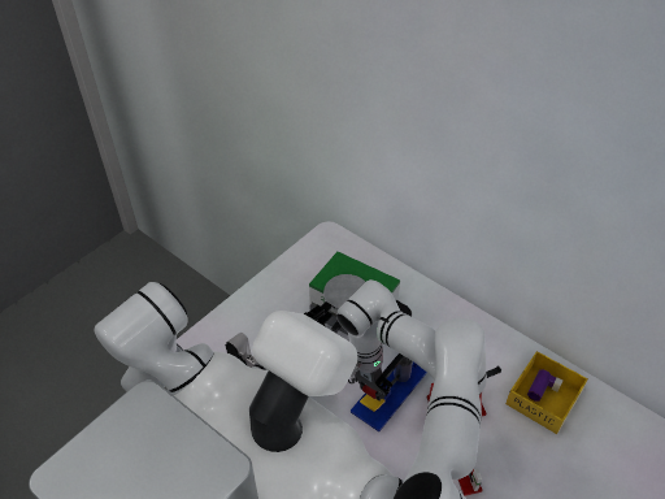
The 3D distance between the spot at 250,360 and the bin @ 553,408 comes to 0.7m.
The 3D distance between the spot at 259,354 and the spot at 533,165 comes to 0.7m.
The 3D distance between the spot at 459,437 and the spot at 459,203 comes to 0.8m.
The 3D distance between the spot at 652,348 and the spot at 322,480 comes to 0.9m.
